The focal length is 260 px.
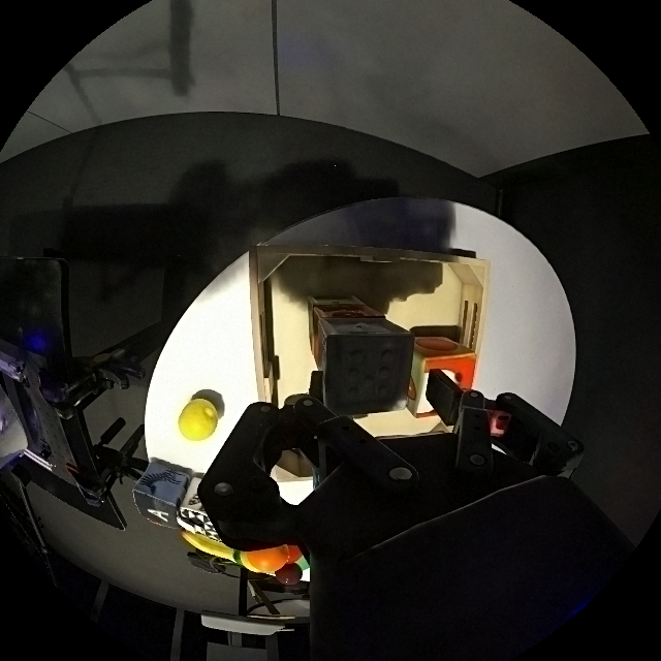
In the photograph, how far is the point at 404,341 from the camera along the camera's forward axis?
0.506 ft

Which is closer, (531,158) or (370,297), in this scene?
(370,297)

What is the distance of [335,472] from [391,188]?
1130mm

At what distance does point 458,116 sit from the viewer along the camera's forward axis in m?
0.582

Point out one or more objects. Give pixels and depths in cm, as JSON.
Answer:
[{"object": "yellow fruit", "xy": [191, 427], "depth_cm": 26.9}, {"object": "grey cube", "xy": [360, 364], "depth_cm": 15.7}, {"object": "red-orange cube", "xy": [364, 310], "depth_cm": 24.1}, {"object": "dark purple plum", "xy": [287, 571], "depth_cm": 31.4}]

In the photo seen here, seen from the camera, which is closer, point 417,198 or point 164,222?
point 417,198

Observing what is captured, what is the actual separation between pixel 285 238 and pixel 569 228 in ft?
3.458

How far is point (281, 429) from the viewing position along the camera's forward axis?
103mm

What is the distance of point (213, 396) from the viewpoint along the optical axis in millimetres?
318

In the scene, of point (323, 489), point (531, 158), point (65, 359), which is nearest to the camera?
point (323, 489)

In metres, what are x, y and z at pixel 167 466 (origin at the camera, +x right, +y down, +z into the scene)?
(-0.277, 0.231, 0.337)

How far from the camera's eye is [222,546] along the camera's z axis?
38.7 cm

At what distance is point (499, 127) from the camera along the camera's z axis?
1.793ft

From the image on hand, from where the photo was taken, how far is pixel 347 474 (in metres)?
0.070

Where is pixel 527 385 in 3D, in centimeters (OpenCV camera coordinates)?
(40.2, 11.3, 41.3)

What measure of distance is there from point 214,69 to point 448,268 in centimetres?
94.8

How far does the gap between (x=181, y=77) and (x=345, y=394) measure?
1.106m

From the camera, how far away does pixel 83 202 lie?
2.410 feet
